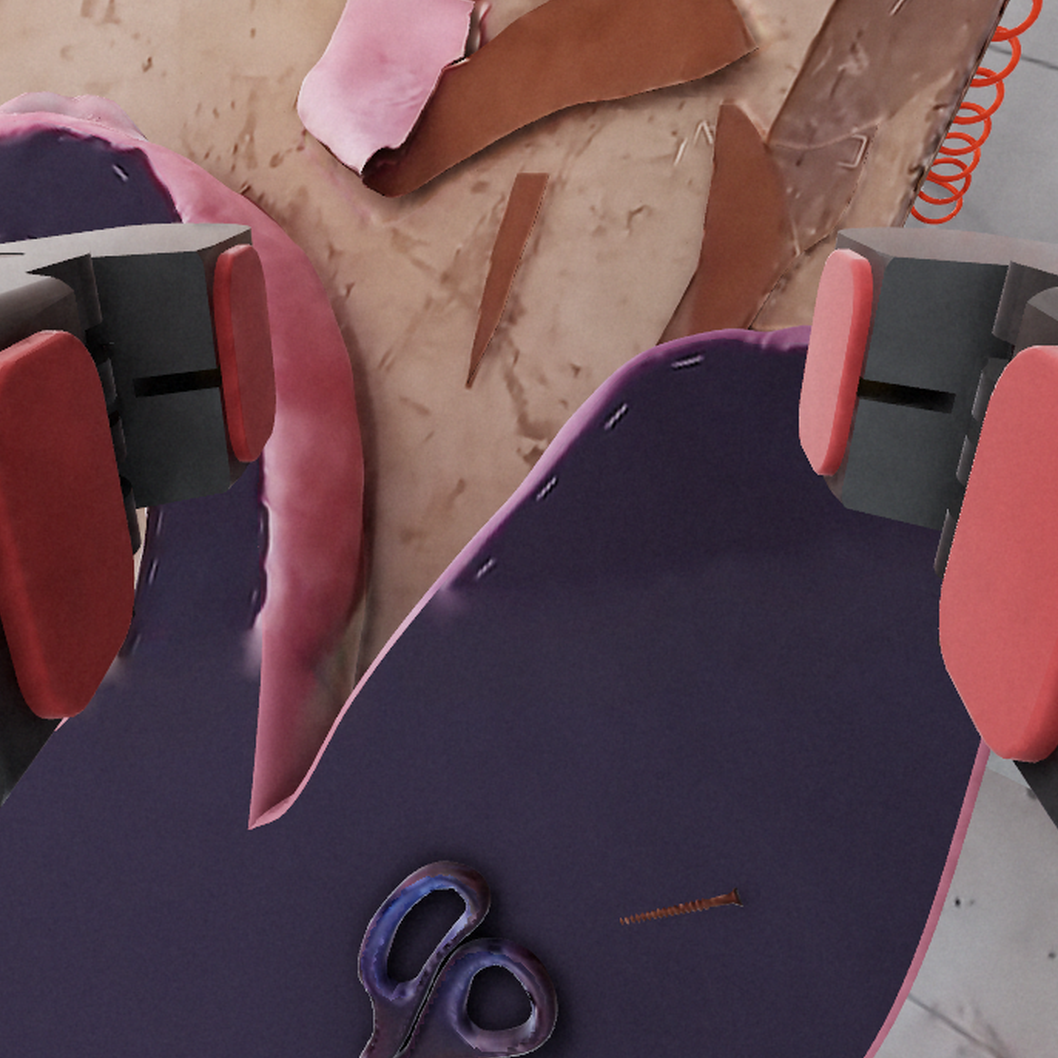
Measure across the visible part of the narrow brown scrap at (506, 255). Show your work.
True size ≈ 9.9 cm
Edge pixels: (468, 369), (534, 172)
Size in pixels = √((534 − 468)² + (369 − 172)²) = 208 px
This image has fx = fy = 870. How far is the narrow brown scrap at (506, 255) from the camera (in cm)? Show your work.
Depth = focal length × true size ÷ size in pixels = 870 × 9.9 ÷ 208 = 41.4 cm
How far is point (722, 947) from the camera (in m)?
0.314
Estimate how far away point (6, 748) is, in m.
0.074
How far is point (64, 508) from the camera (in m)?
0.080
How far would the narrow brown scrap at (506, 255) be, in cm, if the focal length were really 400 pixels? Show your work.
Depth = focal length × true size ÷ size in pixels = 400 × 9.9 ÷ 208 = 19.0 cm
